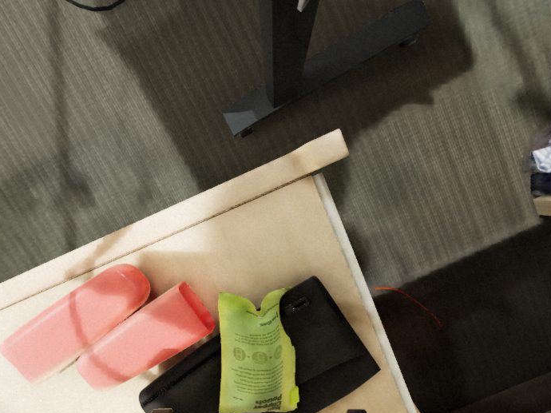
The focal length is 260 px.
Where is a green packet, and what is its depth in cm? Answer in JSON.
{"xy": [253, 339], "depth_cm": 17.6}
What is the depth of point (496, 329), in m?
0.956
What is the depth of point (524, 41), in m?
0.810
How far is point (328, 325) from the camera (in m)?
0.193
